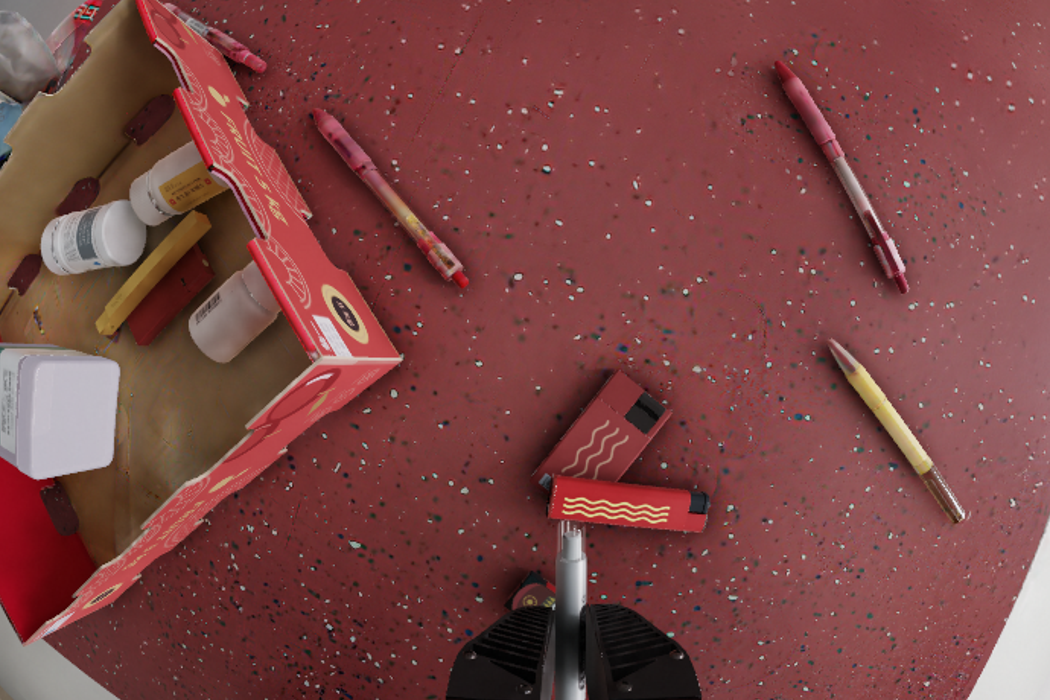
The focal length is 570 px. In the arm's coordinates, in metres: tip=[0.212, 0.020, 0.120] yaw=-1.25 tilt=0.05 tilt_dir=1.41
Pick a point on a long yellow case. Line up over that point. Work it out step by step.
Long yellow case: pixel (186, 241)
Where the gripper would land: (578, 539)
Error right in the image ≈ -0.218 m
Error up in the image ≈ 0.162 m
Image right, in the arm's axes = (cos(yaw), sin(yaw)) = (cos(-1.25), sin(-1.25)) = (0.315, -0.949)
Image up, in the arm's axes = (-sin(yaw), cos(yaw)) = (0.949, 0.315)
Move = error right × image right + error up × image up = -0.218 × (0.315, -0.949) + 0.162 × (0.949, 0.315) = (0.085, 0.258) m
Goal = tip + move = (0.212, 0.020) + (0.085, 0.258) = (0.297, 0.278) m
Length of the move = √(0.085² + 0.258²) = 0.272 m
Lined up to begin with (within 0.02 m)? 0.272 ≥ 0.02, so no
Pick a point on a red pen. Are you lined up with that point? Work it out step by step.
Red pen: pixel (889, 264)
Where the gripper would land: (578, 539)
Error right in the image ≈ 0.164 m
Error up in the image ≈ 0.144 m
Image right, in the arm's axes = (cos(yaw), sin(yaw)) = (cos(-1.25), sin(-1.25)) = (0.315, -0.949)
Image up, in the arm's axes = (-sin(yaw), cos(yaw)) = (0.949, 0.315)
Move = error right × image right + error up × image up = 0.164 × (0.315, -0.949) + 0.144 × (0.949, 0.315) = (0.188, -0.110) m
Goal = tip + move = (0.212, 0.020) + (0.188, -0.110) = (0.400, -0.090) m
Length of the move = √(0.188² + (-0.110)²) = 0.218 m
Lined up (within 0.02 m)? 0.218 ≥ 0.02, so no
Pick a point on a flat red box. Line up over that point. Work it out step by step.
Flat red box: pixel (146, 323)
Where the gripper would land: (578, 539)
Error right in the image ≈ -0.257 m
Error up in the image ≈ 0.119 m
Image right, in the arm's axes = (cos(yaw), sin(yaw)) = (cos(-1.25), sin(-1.25)) = (0.315, -0.949)
Image up, in the arm's axes = (-sin(yaw), cos(yaw)) = (0.949, 0.315)
Move = error right × image right + error up × image up = -0.257 × (0.315, -0.949) + 0.119 × (0.949, 0.315) = (0.032, 0.281) m
Goal = tip + move = (0.212, 0.020) + (0.032, 0.281) = (0.244, 0.301) m
Length of the move = √(0.032² + 0.281²) = 0.283 m
Lined up to begin with (within 0.02 m)? 0.283 ≥ 0.02, so no
